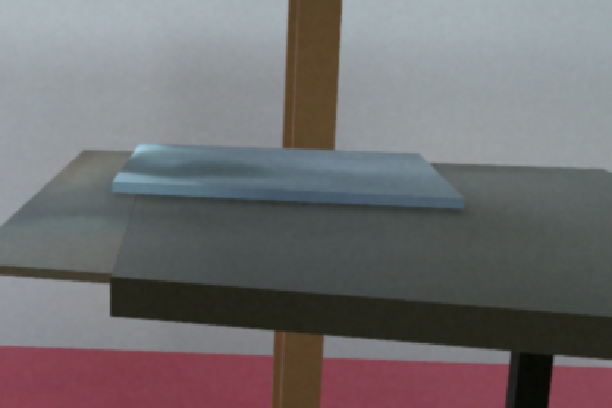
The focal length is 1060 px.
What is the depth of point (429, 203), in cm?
68.6
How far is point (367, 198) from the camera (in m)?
0.689
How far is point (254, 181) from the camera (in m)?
0.725
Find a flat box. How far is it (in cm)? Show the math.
Location: (219, 162)
Edge pixels: (123, 166), (447, 181)
Apparent size = sqrt((447 - 123)**2 + (181 - 166)**2) = 324 px
Real size ~ 23.3 cm
Depth = focal length * real size / apparent size = 1060 * 23.3 / 324 = 76.2 cm
